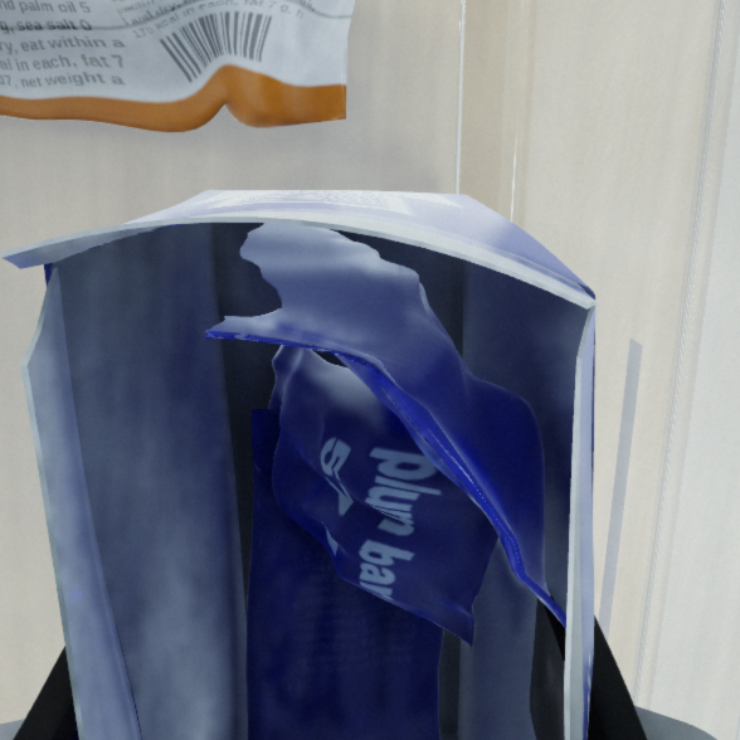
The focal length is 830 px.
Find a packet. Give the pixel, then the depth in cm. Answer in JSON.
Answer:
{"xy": [395, 317], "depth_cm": 12.3}

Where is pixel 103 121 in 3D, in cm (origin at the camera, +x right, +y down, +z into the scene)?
(-7.2, -6.7, 22.5)

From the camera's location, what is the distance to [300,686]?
8.40 inches

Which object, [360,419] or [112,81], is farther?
[112,81]

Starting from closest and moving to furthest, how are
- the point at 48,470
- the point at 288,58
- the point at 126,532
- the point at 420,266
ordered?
the point at 48,470, the point at 126,532, the point at 288,58, the point at 420,266

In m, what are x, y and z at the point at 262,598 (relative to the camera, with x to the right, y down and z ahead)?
(-0.028, 0.058, 0.212)

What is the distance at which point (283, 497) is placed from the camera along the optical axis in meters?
0.210

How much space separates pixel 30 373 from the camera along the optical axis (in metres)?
0.062

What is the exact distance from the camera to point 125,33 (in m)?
0.212

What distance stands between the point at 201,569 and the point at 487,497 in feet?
0.325

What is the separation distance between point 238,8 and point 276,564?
0.454ft

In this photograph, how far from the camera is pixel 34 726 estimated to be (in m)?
0.104

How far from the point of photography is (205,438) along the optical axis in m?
0.192

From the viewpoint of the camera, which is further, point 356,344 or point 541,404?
point 541,404

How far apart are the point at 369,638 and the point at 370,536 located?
2.39 inches

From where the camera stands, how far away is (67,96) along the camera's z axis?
22.5 cm

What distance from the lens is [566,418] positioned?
11.6cm

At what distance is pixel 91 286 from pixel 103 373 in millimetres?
13
